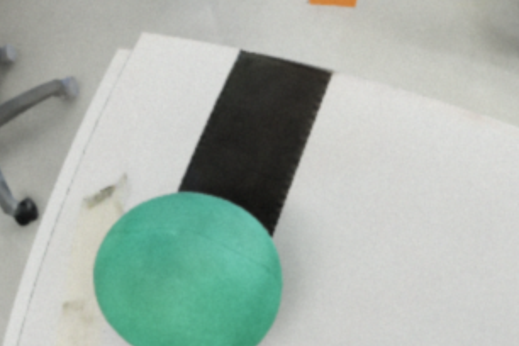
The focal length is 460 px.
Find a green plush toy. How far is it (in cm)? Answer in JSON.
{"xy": [214, 284], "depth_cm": 13.9}
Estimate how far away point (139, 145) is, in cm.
21.1
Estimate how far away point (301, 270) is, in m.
0.195
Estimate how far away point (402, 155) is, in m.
0.205
